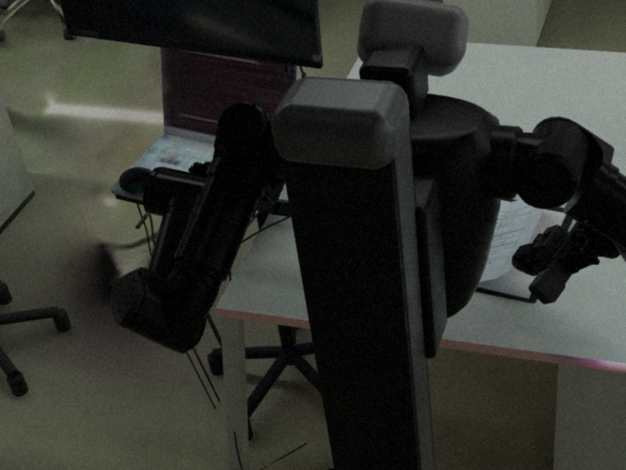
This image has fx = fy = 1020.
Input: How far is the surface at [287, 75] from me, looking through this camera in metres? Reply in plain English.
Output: It's 2.23 m away.
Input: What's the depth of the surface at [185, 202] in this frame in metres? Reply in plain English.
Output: Estimated at 1.65 m.
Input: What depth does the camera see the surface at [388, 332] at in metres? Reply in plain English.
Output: Maybe 1.40 m.
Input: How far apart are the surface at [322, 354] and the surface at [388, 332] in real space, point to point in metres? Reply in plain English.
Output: My estimate is 0.12 m.
